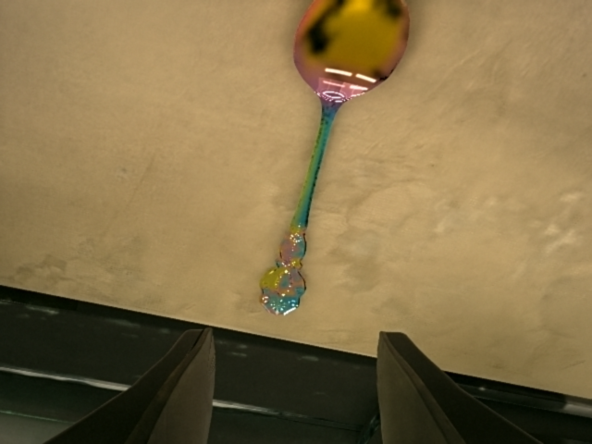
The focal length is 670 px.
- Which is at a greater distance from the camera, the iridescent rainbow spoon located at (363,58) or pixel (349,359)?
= pixel (349,359)
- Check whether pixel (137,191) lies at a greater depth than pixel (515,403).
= no
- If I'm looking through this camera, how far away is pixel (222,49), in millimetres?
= 275
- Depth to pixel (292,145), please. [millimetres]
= 307
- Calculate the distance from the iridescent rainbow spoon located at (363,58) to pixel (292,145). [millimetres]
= 54
